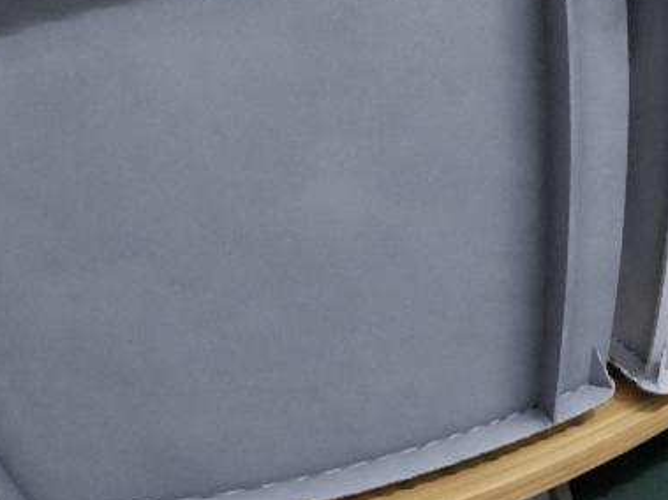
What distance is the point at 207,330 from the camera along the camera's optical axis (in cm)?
19.9

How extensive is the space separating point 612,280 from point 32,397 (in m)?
0.290

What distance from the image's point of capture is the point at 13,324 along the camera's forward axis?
0.182 metres

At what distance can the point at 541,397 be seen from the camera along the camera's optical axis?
0.250 meters

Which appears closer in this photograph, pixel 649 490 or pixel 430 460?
pixel 430 460

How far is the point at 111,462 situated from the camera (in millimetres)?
217

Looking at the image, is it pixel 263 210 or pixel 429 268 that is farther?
pixel 429 268

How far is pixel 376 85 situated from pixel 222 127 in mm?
57

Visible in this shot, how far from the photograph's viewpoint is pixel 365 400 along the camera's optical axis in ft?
0.750

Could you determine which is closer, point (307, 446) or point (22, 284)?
point (22, 284)

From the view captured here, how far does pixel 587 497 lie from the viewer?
415mm

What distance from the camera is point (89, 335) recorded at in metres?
0.190

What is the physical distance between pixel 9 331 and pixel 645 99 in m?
0.324

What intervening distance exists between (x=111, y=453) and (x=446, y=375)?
167 millimetres

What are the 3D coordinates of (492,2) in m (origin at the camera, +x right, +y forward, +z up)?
(0.059, 0.169, 0.095)

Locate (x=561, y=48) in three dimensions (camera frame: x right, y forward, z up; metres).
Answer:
(0.087, 0.168, 0.077)

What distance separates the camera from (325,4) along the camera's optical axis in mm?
159

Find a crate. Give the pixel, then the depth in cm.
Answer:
[192, 168], 17.3 cm
